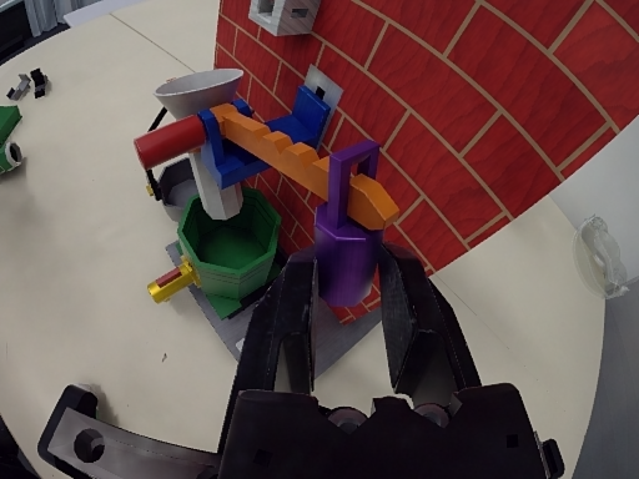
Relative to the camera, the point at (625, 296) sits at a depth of 399 mm.
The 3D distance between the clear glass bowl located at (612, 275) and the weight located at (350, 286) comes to 661 mm.
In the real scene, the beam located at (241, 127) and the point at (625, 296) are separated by 821 mm, point to point.
